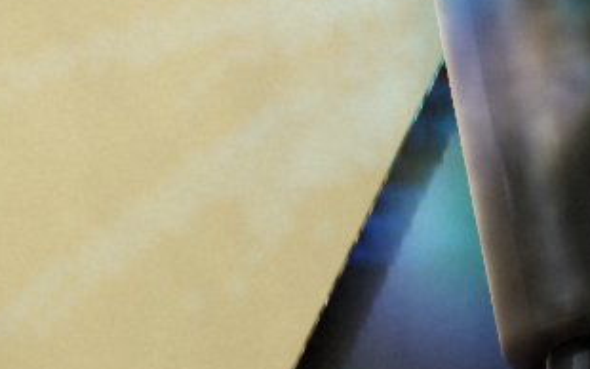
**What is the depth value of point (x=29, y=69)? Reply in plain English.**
The camera sees point (x=29, y=69) at a depth of 53.4 cm.

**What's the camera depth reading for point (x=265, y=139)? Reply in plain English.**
From where the picture was taken, point (x=265, y=139) is about 53.1 cm away.

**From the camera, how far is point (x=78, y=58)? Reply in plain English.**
The range from the camera to point (x=78, y=58) is 53.4 cm.

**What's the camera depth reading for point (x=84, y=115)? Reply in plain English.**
The distance between the lens and point (x=84, y=115) is 53.2 cm.

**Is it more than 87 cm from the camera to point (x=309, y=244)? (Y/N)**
N

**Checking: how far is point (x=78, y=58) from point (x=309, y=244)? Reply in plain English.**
The vector from point (x=78, y=58) to point (x=309, y=244) has a length of 3.1 cm.

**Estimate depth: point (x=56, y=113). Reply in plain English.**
By my estimate, point (x=56, y=113) is 53.2 cm from the camera.

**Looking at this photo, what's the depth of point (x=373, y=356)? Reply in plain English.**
The distance from the camera to point (x=373, y=356) is 52.7 cm.

